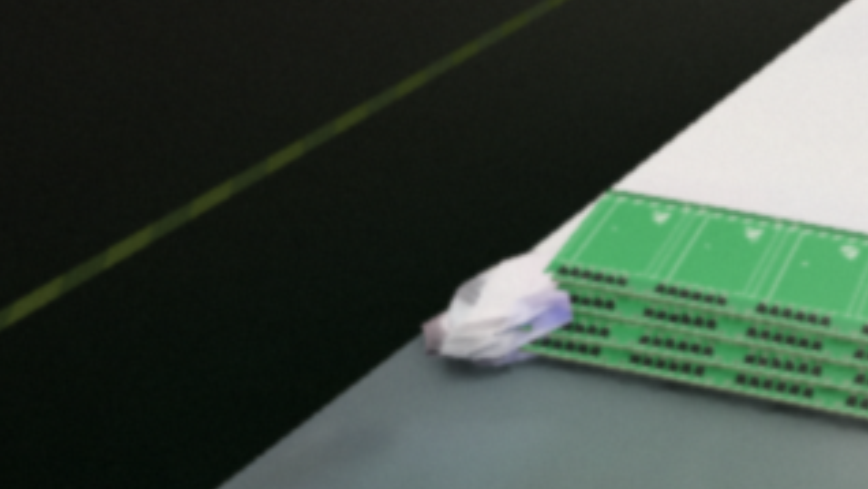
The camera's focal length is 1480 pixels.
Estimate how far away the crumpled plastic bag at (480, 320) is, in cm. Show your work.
Physical size ≈ 5.6 cm
Endpoints: (425, 339), (567, 292)
Size in pixels = √((567 − 425)² + (339 − 292)²) = 150 px
Depth = focal length × physical size ÷ size in pixels = 1480 × 5.6 ÷ 150 = 55.3 cm
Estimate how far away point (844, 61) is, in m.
0.778
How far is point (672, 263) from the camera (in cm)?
56.8
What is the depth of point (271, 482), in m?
0.478
